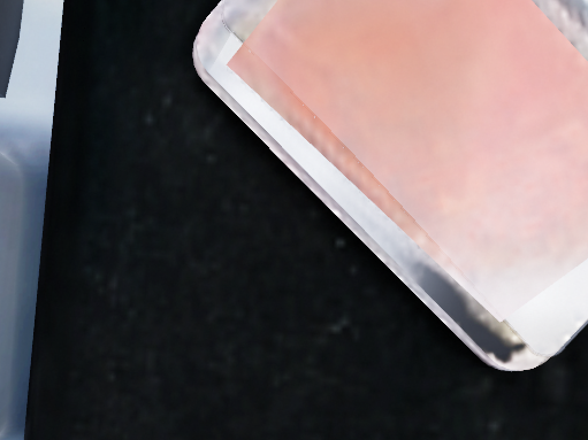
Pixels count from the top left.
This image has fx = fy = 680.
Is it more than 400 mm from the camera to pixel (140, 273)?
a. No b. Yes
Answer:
a.
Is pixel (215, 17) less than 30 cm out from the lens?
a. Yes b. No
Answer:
a.
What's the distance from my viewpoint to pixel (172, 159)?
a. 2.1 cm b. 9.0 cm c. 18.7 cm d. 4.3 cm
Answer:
c.
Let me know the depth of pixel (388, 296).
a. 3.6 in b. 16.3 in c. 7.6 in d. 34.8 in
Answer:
c.
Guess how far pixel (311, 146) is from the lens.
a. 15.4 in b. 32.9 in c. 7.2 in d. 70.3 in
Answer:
c.
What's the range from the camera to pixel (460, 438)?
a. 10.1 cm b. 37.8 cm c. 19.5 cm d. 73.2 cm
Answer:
c.
